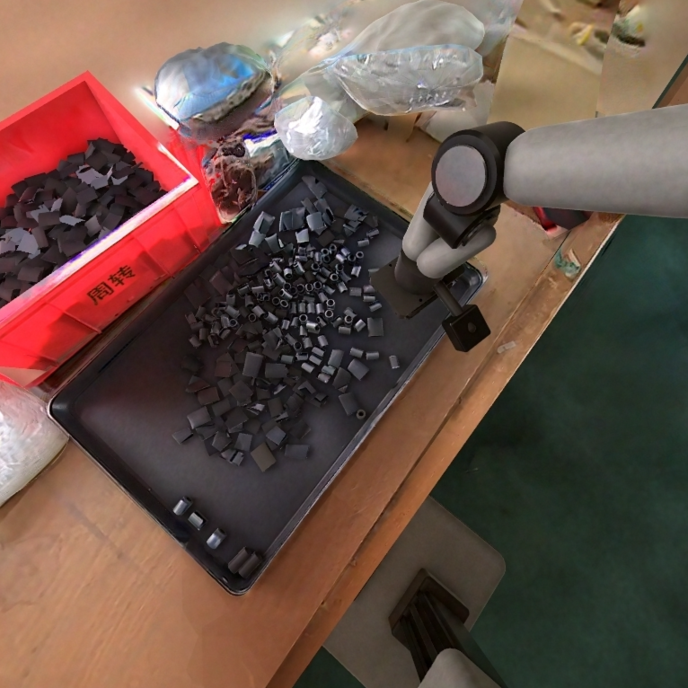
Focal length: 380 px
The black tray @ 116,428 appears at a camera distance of 57.1 cm.
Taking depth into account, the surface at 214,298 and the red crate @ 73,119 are 34.0 cm apart.
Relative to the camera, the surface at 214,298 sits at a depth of 63.2 cm.
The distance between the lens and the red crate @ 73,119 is 58.1 cm.
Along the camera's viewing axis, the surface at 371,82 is 63.2 cm out.
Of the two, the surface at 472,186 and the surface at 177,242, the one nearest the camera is the surface at 472,186.
